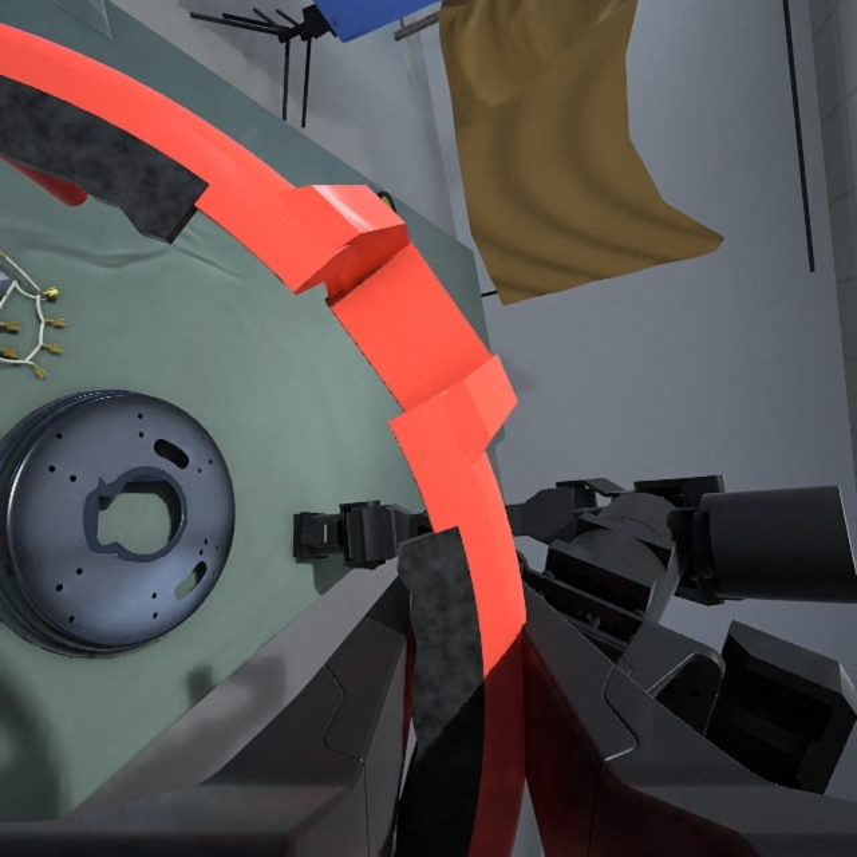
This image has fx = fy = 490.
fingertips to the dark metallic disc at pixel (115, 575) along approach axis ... 267 mm
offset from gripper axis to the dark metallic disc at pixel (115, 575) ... Left 269 mm, down 179 mm
